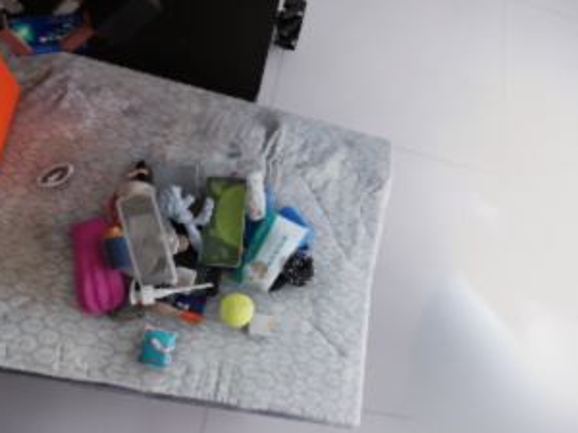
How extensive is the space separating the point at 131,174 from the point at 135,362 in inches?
12.30

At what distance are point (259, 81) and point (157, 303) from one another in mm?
563

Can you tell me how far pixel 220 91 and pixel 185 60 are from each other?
104 mm

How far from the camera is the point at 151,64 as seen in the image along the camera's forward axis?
0.968 meters

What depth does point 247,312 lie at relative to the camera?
2.284 feet

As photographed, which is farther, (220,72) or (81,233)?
(220,72)

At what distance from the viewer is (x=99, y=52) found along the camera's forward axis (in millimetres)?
952

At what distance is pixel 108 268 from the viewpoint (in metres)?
0.695

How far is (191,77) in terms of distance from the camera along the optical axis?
0.978m

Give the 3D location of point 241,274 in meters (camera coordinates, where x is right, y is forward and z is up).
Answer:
(-0.081, 0.721, -0.097)

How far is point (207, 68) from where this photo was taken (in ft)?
3.259

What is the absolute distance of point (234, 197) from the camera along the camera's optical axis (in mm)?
741

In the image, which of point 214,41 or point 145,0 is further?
point 214,41

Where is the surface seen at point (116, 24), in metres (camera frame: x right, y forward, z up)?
(-0.237, 0.612, 0.261)

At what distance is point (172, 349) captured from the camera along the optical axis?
2.237 ft

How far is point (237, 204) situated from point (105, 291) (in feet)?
0.824

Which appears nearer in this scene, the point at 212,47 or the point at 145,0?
the point at 145,0
